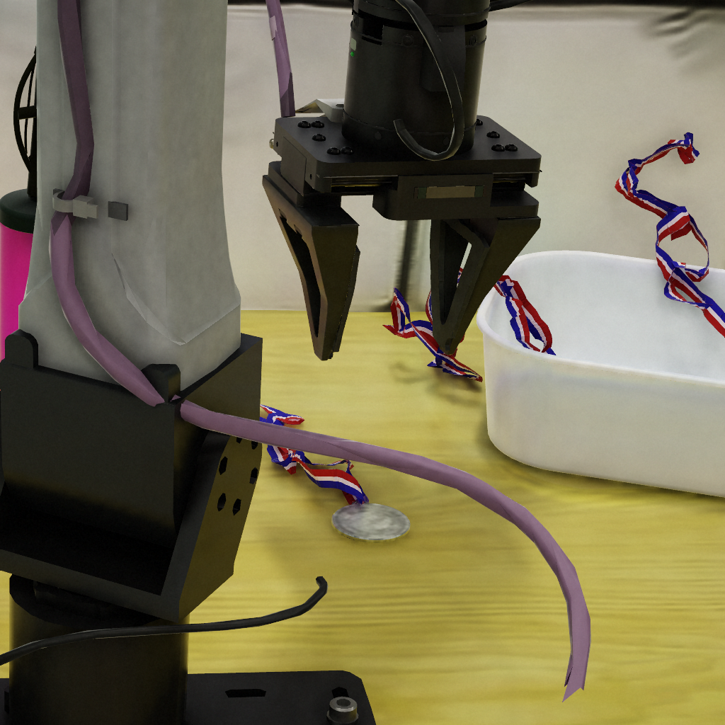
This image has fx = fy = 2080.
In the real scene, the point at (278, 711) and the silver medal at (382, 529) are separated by 21 cm, point to point.
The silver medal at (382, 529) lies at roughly 96 cm from the camera.
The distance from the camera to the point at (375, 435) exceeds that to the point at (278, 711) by 31 cm.
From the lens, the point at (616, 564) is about 95 cm away.
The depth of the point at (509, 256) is 90 cm.
